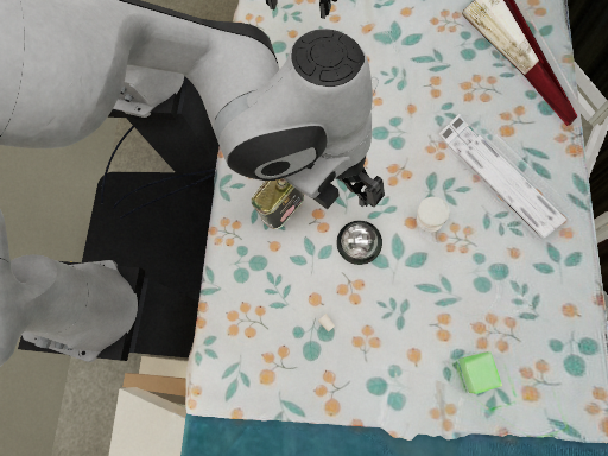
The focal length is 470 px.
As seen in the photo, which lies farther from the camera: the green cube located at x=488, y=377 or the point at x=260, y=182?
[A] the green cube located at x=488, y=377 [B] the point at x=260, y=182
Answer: [B]
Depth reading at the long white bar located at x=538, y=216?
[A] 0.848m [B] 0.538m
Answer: [A]
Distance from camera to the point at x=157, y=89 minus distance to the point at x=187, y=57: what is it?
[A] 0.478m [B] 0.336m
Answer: [A]
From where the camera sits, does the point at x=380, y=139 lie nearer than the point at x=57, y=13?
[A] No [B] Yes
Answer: [A]
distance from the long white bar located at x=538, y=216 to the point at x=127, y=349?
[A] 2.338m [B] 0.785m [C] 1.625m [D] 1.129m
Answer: [B]
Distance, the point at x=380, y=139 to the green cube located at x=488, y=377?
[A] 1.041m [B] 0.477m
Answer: [B]
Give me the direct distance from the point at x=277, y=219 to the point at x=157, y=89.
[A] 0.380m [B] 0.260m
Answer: [A]
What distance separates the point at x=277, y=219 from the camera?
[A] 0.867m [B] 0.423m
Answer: [A]
